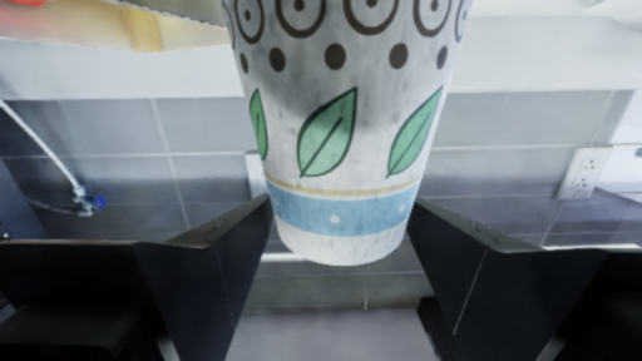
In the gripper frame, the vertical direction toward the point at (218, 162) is down.
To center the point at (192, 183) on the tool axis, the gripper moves 10.5 in to the left and 5.0 in down.
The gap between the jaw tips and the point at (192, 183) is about 16.5 in.
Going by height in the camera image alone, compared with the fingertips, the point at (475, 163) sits higher.
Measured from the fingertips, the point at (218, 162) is 14.8 in away.
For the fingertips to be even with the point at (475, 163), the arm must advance 12.6 in.
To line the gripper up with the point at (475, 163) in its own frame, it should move 11.6 in to the right and 3.6 in down.
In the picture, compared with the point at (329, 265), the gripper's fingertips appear higher.
